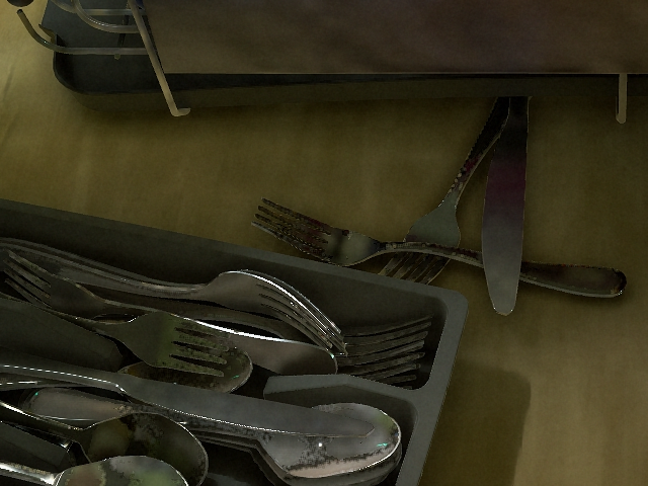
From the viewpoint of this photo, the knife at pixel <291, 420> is 63 centimeters away.
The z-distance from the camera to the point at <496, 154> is 75 centimeters.
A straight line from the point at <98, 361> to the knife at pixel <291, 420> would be 12 centimeters long.
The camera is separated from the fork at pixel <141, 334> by 69 centimeters.
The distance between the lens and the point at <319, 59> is 72 centimeters.
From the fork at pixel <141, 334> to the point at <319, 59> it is 17 centimeters.
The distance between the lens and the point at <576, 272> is 71 centimeters.
